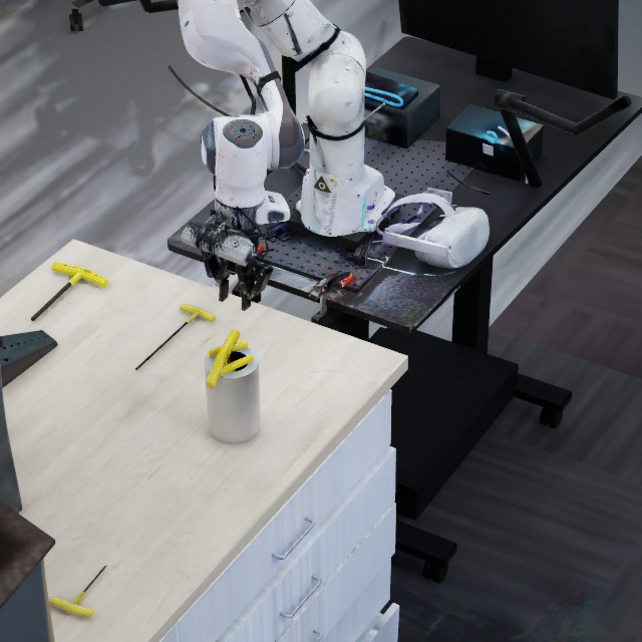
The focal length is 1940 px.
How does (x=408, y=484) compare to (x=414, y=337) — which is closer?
(x=408, y=484)

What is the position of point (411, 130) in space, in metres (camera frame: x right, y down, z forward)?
(0.202, -0.424, 4.314)

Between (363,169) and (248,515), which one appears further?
(363,169)

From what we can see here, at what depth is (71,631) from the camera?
318.4 centimetres

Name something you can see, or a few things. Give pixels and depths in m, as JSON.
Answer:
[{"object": "headset", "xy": [433, 243], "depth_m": 3.907}, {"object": "drawer", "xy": [308, 558], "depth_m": 3.637}, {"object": "yellow wrench", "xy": [90, 275], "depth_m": 3.973}]

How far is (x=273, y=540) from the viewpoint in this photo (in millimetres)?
3500

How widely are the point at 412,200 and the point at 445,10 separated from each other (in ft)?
2.387

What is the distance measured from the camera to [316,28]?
3.728m

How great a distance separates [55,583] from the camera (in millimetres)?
3274

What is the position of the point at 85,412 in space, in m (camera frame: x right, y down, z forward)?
(-0.443, 0.173, 3.642)

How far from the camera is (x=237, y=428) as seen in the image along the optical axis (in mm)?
3544

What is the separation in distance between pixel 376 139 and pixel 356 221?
440 millimetres

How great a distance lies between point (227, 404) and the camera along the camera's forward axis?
11.517 feet

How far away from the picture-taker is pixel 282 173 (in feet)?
13.955

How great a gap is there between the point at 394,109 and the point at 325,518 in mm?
1047

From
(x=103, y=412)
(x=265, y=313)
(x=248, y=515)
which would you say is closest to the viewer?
(x=248, y=515)

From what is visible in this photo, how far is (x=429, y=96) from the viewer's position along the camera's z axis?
434.6cm

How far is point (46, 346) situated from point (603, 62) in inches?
56.69
